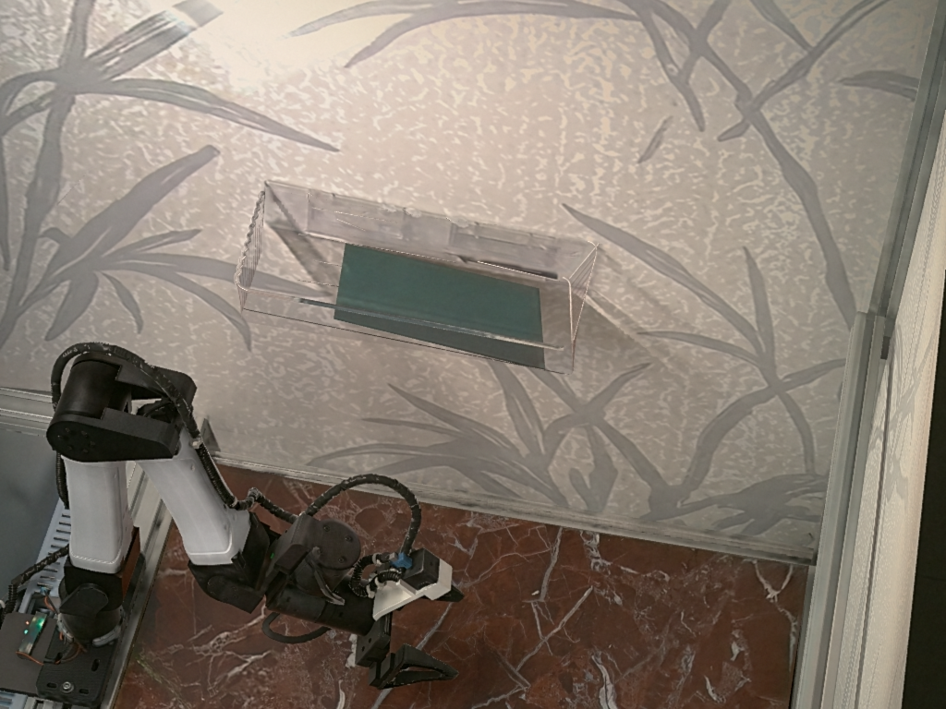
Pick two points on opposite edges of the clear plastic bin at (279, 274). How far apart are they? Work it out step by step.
Physical size ≈ 36.0 cm
Edges: (241, 250), (581, 309)
Size in pixels = √((581 - 241)² + (309 - 250)²) = 345 px
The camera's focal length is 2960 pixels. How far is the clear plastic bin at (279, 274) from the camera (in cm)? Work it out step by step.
Depth = focal length × physical size / size in pixels = 2960 × 36.0 / 345 = 308.9 cm
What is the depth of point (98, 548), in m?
3.025
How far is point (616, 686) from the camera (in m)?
3.170
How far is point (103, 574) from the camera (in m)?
3.045
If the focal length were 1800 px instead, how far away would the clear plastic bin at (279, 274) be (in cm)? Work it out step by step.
Depth = focal length × physical size / size in pixels = 1800 × 36.0 / 345 = 187.8 cm
